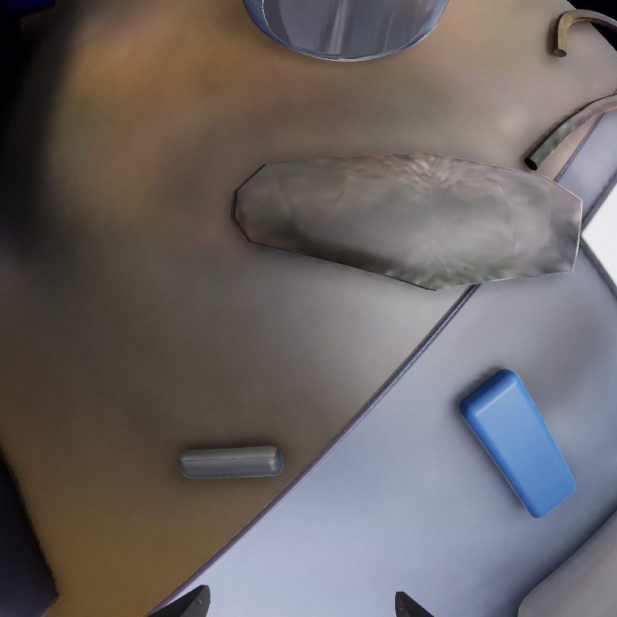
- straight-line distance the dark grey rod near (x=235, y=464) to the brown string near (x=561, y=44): 0.192 metres
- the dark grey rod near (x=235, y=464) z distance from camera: 0.111 metres
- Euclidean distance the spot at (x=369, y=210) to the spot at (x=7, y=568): 0.232 metres
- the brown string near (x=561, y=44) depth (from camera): 0.089 metres
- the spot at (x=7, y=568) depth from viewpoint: 0.107 metres
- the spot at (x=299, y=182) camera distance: 0.102 metres
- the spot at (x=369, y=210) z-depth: 0.101 metres
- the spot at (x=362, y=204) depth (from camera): 0.101 metres
